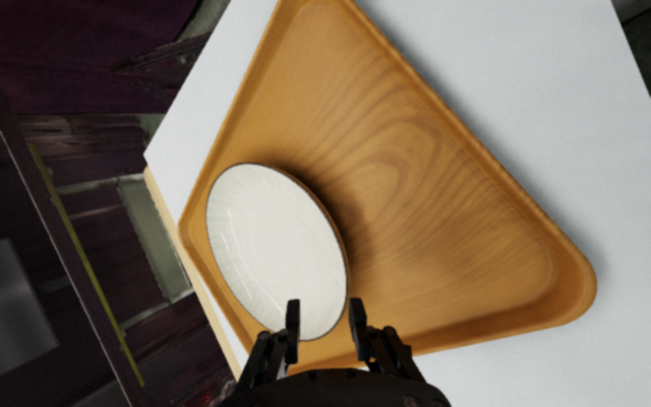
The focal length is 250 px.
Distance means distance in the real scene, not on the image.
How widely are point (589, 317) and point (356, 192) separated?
5.89 inches

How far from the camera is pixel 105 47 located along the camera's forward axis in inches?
45.52

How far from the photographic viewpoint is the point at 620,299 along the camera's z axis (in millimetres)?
124

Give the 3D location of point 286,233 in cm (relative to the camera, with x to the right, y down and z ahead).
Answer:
(-3.8, 2.9, 23.8)

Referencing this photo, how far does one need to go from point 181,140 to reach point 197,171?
0.047m

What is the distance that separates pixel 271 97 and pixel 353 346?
0.245 metres

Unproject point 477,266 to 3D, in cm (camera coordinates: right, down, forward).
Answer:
(9.6, 4.0, 15.5)

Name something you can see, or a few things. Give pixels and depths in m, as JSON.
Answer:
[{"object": "beige plate", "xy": [276, 213], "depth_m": 0.239}]

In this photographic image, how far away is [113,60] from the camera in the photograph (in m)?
1.171

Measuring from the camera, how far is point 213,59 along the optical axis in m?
0.247

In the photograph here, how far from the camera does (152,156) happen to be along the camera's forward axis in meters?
0.387

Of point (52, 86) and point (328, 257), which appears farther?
point (52, 86)

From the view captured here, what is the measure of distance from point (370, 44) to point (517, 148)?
0.106 metres

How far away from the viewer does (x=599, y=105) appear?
11.0cm

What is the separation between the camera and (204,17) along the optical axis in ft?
3.865

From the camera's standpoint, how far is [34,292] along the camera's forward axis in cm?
108.5

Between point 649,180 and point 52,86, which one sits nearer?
point 649,180

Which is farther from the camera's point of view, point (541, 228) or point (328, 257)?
point (328, 257)
